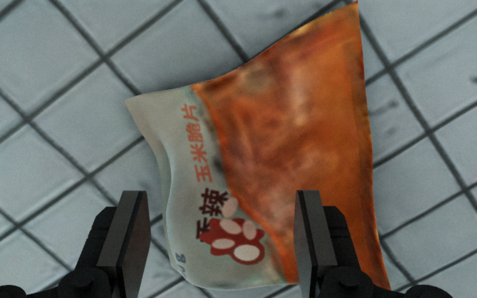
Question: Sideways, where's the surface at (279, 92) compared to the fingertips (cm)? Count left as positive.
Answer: -2.1

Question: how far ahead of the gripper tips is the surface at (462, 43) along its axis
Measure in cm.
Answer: 7.6

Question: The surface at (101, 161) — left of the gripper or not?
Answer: Yes.

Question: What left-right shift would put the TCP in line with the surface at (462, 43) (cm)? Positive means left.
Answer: -9.8

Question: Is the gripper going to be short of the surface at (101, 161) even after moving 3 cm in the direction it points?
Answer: Yes.

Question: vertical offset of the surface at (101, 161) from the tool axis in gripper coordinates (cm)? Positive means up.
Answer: -2.3

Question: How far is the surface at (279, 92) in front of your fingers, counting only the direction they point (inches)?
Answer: 1.8

